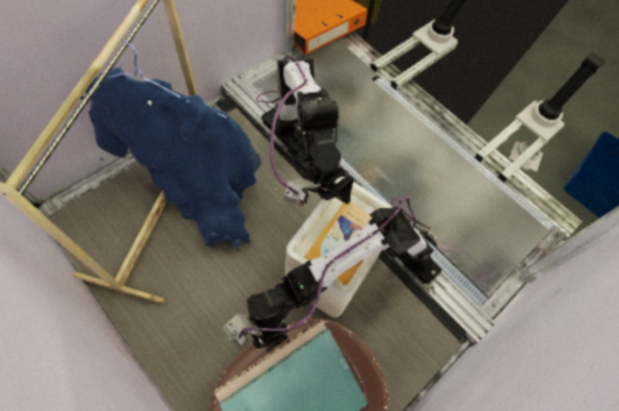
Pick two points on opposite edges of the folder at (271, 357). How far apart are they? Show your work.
Actual size ≈ 30.3 cm
Endpoints: (217, 396), (322, 322)
Size in pixels = sqrt((322 - 217)^2 + (396 - 322)^2) = 128 px
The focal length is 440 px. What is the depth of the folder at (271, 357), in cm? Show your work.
Distance = focal length * actual size / size in pixels = 440 * 30.3 / 128 = 104.2 cm
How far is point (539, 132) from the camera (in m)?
1.629
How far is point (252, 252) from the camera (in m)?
1.348
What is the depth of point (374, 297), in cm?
132.2
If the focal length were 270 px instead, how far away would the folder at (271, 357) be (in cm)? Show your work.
Distance = focal length * actual size / size in pixels = 270 * 30.3 / 128 = 63.9 cm
